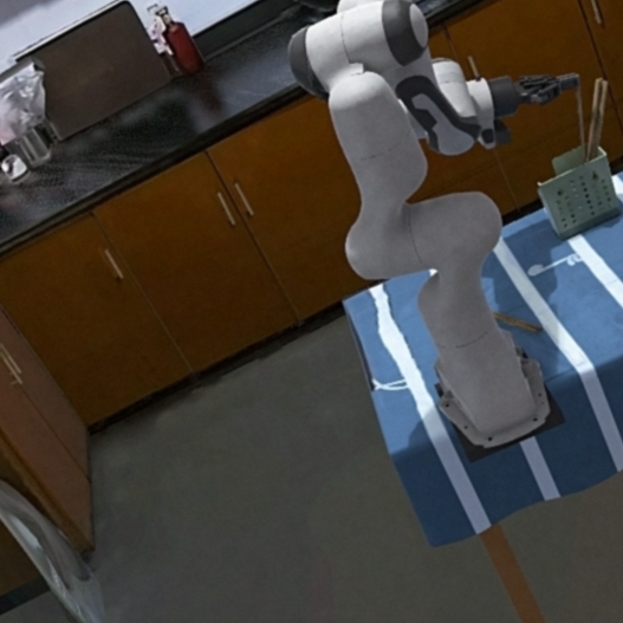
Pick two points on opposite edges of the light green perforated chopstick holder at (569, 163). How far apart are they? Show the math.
True size ≈ 13.9 cm
Opposite edges: (542, 202), (609, 171)
Size in the image = √((609 - 542)² + (202 - 171)²) = 74 px
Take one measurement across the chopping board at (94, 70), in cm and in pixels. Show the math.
True size ≈ 32.2 cm
Opposite edges: (69, 24), (117, 112)
Size in the image = √((117 - 69)² + (112 - 24)²) = 100 px
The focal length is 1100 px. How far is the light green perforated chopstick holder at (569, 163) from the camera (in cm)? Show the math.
Distance = focal length · true size / size in the image = 1100 · 13.9 / 74 = 206.6 cm
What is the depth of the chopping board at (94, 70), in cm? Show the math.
Distance = focal length · true size / size in the image = 1100 · 32.2 / 100 = 354.2 cm
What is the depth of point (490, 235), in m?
1.71
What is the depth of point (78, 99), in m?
3.68
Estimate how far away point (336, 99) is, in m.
1.64
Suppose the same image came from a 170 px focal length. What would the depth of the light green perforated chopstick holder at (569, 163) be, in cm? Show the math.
Distance = focal length · true size / size in the image = 170 · 13.9 / 74 = 31.9 cm
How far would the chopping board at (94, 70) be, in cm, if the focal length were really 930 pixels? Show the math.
Distance = focal length · true size / size in the image = 930 · 32.2 / 100 = 299.5 cm
